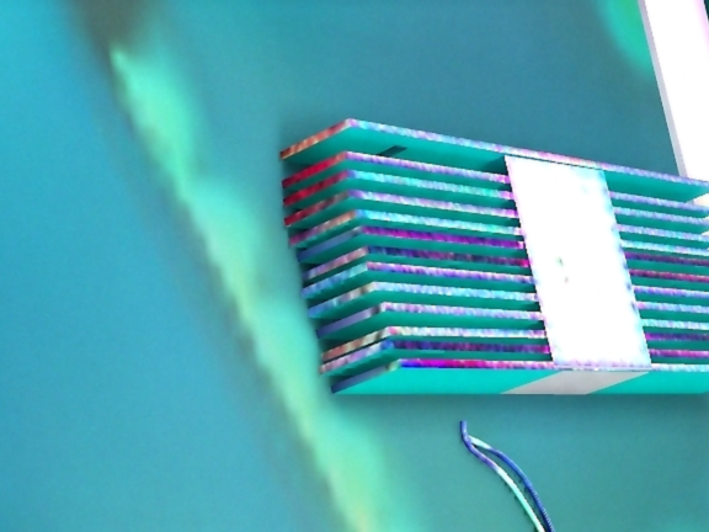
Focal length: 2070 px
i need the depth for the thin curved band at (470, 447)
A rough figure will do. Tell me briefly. It's roughly 54cm from the lens.
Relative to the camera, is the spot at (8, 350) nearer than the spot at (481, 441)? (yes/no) yes
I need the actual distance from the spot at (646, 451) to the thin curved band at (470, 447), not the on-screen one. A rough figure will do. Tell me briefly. It's about 9cm.
